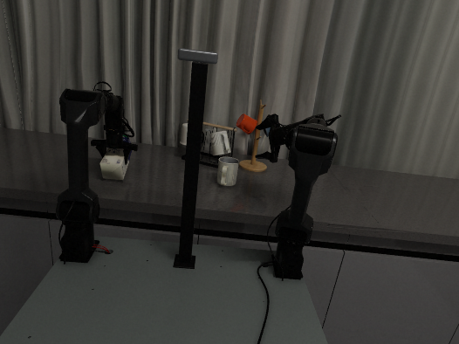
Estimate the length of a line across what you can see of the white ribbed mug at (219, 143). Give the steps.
True size ≈ 9.7 cm
Edges: (217, 131), (222, 154)
Apparent size = √((222 - 217)² + (154 - 131)²) = 24 px
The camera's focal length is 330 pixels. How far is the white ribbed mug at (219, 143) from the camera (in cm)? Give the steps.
Depth = focal length × true size / apparent size = 330 × 9.7 / 24 = 133.4 cm
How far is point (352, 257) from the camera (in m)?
1.184
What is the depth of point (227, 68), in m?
1.593
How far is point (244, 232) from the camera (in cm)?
115.3
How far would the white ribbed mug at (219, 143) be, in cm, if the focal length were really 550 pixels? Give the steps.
Depth = focal length × true size / apparent size = 550 × 9.7 / 24 = 222.3 cm
